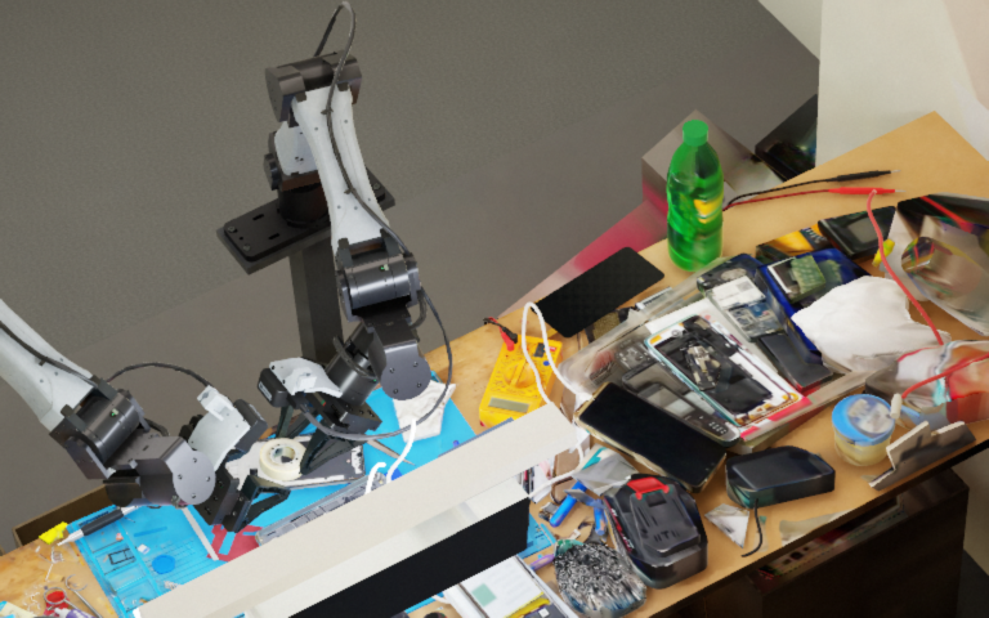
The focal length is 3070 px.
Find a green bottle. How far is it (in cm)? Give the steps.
Position in the image: (694, 211)
Opposite edges: (668, 206), (722, 206)
Span in the image = 722 - 668 = 54 px
True span: about 6.4 cm
Distance from the camera = focal length * true span / span in the image = 3070 * 6.4 / 54 = 363.9 cm
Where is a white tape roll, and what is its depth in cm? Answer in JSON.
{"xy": [278, 447], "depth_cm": 343.2}
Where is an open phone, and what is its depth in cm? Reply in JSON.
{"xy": [744, 375], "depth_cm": 355.6}
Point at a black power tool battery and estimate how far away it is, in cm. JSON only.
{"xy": [670, 519], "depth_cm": 338.8}
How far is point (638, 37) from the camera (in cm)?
510.0
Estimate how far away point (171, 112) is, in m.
5.030
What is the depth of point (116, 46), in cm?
514.5
